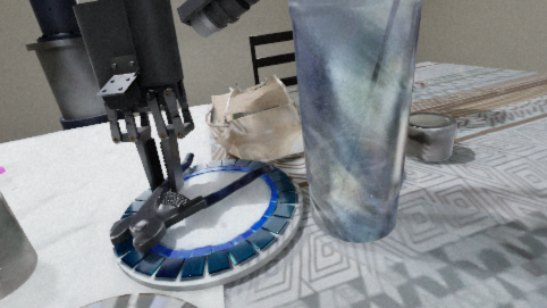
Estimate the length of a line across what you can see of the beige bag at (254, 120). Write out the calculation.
Real span ≈ 13.6 cm
Edges: (211, 130), (297, 111)
Span in the image = √((297 − 211)² + (130 − 111)²) = 88 px
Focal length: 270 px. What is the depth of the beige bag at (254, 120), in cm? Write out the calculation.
Distance = focal length × real span / span in the image = 270 × 13.6 / 88 = 41.7 cm
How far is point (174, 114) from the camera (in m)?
0.27
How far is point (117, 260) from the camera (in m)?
0.24
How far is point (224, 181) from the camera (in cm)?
34.3
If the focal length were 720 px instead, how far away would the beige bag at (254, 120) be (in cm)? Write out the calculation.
Distance = focal length × real span / span in the image = 720 × 13.6 / 88 = 111.3 cm
